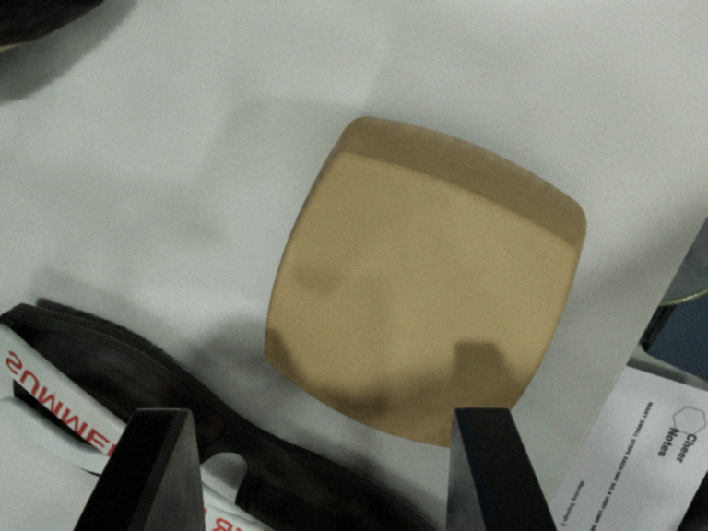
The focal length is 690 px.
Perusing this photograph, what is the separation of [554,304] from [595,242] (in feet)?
0.176

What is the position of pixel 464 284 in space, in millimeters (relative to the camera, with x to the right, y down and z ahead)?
(19, 3, 116)

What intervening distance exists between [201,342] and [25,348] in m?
0.045

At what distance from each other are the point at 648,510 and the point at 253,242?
351 millimetres

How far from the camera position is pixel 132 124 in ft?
0.583

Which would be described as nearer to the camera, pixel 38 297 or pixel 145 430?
pixel 145 430

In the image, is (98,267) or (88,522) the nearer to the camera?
(88,522)

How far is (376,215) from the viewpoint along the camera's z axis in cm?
11.6

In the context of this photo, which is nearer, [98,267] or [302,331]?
[302,331]

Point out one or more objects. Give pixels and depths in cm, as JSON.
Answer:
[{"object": "light tan block", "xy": [455, 265], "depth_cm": 11.5}]

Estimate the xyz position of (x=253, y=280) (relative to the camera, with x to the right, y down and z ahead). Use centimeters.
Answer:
(-2.7, 0.4, 18.5)

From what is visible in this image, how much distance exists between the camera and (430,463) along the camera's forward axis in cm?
19.1

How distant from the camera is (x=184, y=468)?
0.268ft

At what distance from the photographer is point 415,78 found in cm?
16.0

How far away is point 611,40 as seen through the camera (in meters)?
0.149

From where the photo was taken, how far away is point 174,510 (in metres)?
0.077

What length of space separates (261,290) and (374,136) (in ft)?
0.239

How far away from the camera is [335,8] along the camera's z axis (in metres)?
0.159
